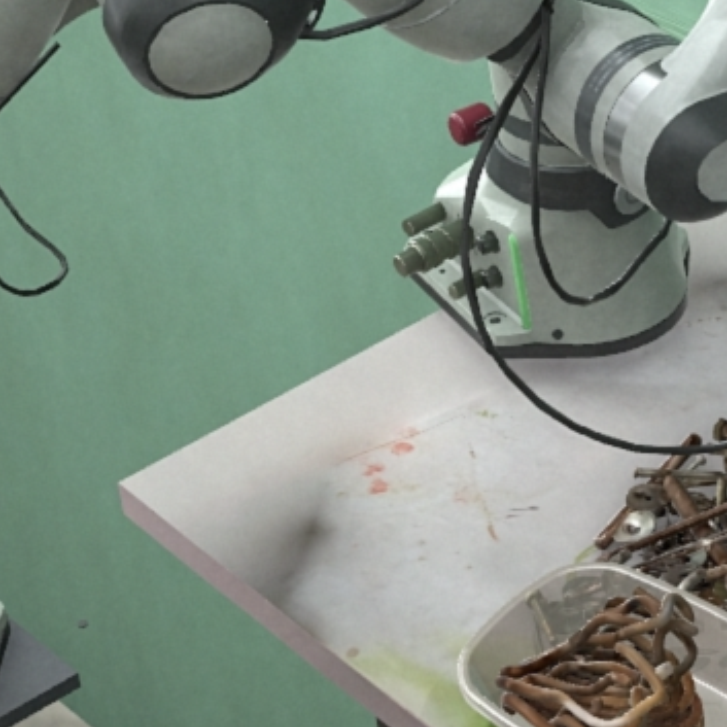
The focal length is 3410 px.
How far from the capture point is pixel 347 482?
2376 mm

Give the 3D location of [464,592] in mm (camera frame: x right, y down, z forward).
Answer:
(67, 152, 2262)

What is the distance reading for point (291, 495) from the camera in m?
2.372

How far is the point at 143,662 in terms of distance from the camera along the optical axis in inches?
154.22

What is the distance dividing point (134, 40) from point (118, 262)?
1721mm

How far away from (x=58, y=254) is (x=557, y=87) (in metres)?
0.351

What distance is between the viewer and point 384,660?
7.262 ft

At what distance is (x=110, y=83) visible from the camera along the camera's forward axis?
338.9cm

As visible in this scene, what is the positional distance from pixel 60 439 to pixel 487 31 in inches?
77.32

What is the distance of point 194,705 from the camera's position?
12.634 feet

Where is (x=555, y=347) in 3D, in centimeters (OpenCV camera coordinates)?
(13.7, -1.2, 244.0)

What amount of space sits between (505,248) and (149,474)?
0.300m

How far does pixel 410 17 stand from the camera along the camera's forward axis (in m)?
1.925

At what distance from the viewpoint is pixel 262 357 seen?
3369mm
